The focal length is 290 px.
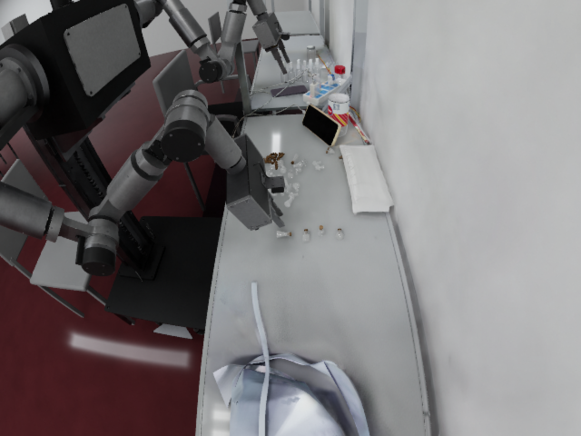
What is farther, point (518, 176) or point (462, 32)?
point (462, 32)

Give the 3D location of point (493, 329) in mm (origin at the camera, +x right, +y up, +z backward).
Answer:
(252, -138, -273)

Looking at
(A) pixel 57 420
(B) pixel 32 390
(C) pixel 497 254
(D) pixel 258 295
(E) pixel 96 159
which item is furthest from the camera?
(B) pixel 32 390

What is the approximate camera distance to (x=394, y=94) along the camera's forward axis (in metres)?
0.596

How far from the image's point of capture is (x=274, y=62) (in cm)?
136.0

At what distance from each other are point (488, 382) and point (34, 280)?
1.540 meters

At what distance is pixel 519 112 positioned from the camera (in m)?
0.215

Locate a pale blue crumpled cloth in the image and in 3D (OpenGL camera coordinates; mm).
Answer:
[271,401], at (-29, -285, -381)

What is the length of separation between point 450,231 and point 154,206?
1784mm

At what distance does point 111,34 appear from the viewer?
413mm

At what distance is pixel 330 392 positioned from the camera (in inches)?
16.49

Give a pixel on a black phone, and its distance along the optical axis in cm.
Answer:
[327,128], 82.6 cm

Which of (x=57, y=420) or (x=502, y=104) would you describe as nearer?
(x=502, y=104)

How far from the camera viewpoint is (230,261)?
0.601 m

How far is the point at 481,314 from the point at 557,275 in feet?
0.486

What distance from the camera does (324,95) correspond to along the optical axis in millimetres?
1012

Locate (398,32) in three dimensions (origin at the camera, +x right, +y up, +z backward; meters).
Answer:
(0.236, 0.403, -0.498)

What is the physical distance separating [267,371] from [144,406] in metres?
1.022

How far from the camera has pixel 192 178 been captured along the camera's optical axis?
1.493 meters

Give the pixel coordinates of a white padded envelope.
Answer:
(362, 192)
